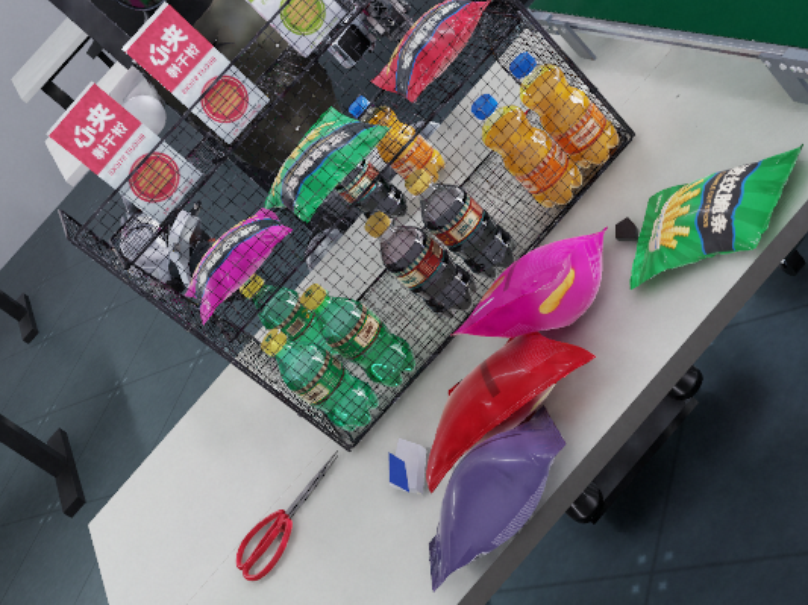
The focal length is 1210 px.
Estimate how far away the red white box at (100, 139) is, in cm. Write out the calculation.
Physical size ≈ 6.7 cm
Opposite edges: (82, 162), (125, 110)
Size in pixels = √((125 - 82)² + (162 - 110)²) = 67 px
Distance from the camera = focal length · physical size / size in pixels = 1210 · 6.7 / 67 = 121.0 cm
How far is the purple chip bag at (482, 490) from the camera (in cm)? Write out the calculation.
Physical size ≈ 8.3 cm
Opposite edges: (460, 459), (513, 533)
Size in pixels = √((513 - 460)² + (533 - 459)²) = 91 px
Distance from the camera = focal length · physical size / size in pixels = 1210 · 8.3 / 91 = 110.4 cm
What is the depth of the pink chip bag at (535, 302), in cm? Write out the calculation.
Physical size ≈ 7.9 cm
Opposite edges: (522, 256), (544, 330)
Size in pixels = √((544 - 522)² + (330 - 256)²) = 77 px
Distance from the camera = focal length · physical size / size in pixels = 1210 · 7.9 / 77 = 124.1 cm
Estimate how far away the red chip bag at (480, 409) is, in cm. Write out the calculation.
Physical size ≈ 16.9 cm
Opposite edges: (429, 454), (560, 341)
Size in pixels = √((560 - 429)² + (454 - 341)²) = 173 px
Distance from the camera = focal length · physical size / size in pixels = 1210 · 16.9 / 173 = 118.2 cm
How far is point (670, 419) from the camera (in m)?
2.153
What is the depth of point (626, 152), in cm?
140.6
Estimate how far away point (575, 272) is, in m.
1.195
